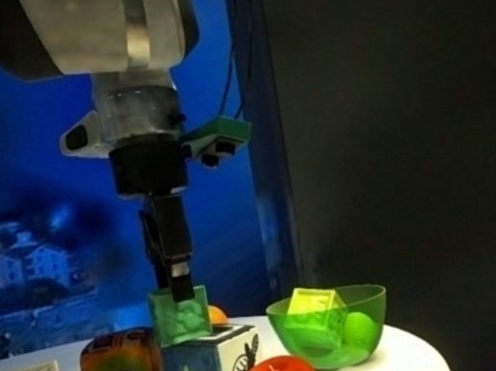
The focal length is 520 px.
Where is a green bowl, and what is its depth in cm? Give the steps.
Pixel: (363, 331)
Endpoints: (277, 337), (384, 320)
Size in the image = sqrt((384 - 277)^2 + (337 - 320)^2) = 108 px
Actual size: about 12.8 cm
Distance from the camera = focal length * actual size / size in the image = 520 * 12.8 / 108 = 61.6 cm
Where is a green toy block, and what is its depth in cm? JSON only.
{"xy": [187, 315], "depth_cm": 53.9}
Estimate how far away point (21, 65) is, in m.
0.416
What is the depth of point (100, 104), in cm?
51.5
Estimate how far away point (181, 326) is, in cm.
53.6
